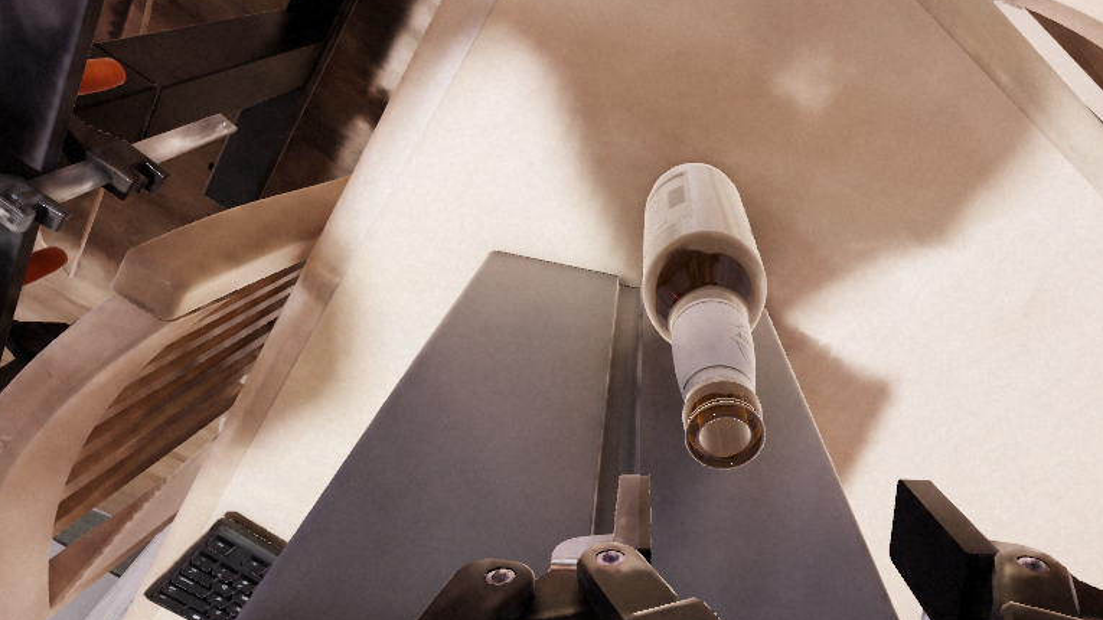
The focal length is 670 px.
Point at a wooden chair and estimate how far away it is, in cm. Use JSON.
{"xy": [59, 423], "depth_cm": 41.3}
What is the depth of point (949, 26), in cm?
35.3
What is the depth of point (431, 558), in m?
0.210
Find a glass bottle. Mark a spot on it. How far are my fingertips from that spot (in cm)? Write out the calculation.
Where the fingertips would meet: at (766, 504), depth ~ 16.8 cm
Glass bottle: at (681, 290), depth ~ 28.2 cm
Forward = object depth - fingertip depth = 28.2 - 16.8 = 11.4 cm
Right of the fingertips ~ -1.3 cm
Down from the fingertips ~ -7.1 cm
Distance = sqrt(forward**2 + right**2 + down**2) = sqrt(11.4**2 + (-1.3)**2 + (-7.1)**2) = 13.5 cm
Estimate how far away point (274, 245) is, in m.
0.412
